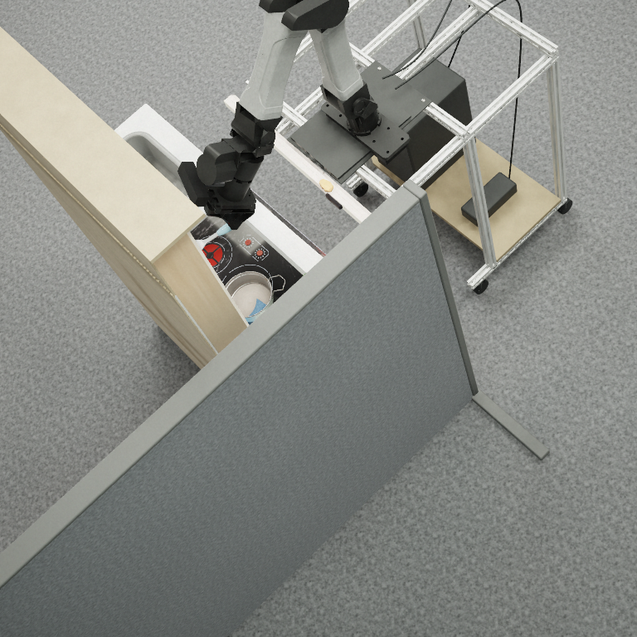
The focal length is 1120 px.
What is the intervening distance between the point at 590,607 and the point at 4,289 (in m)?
1.765

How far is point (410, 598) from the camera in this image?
2.479 meters

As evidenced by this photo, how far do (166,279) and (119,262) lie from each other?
0.491 metres

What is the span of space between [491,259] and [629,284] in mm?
341

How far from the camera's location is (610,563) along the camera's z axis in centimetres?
241.5

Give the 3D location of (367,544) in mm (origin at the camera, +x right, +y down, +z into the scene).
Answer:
(113, 515, 2555)

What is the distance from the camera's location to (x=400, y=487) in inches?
102.26

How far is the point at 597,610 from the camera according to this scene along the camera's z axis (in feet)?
7.803

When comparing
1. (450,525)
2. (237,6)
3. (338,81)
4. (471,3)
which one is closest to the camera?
(338,81)

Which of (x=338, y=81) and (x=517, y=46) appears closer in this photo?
(x=338, y=81)

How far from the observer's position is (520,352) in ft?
8.789

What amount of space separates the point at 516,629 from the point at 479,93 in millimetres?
1429

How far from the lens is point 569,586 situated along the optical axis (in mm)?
2413

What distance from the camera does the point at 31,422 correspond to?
289.8 centimetres

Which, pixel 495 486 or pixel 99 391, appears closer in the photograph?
pixel 495 486

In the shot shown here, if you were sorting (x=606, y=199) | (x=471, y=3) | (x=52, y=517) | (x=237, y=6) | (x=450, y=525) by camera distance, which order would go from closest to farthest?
(x=52, y=517), (x=471, y=3), (x=450, y=525), (x=606, y=199), (x=237, y=6)

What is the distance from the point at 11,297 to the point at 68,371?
1.029 feet

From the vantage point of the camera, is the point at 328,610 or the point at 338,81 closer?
the point at 338,81

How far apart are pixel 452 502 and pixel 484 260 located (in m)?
0.628

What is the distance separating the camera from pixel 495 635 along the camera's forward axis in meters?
2.403

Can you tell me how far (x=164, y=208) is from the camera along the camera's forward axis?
1.761 metres

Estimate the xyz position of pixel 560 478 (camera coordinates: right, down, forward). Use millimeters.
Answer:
(544, 359, 2522)

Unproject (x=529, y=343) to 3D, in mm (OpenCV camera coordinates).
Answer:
(505, 61, 2683)
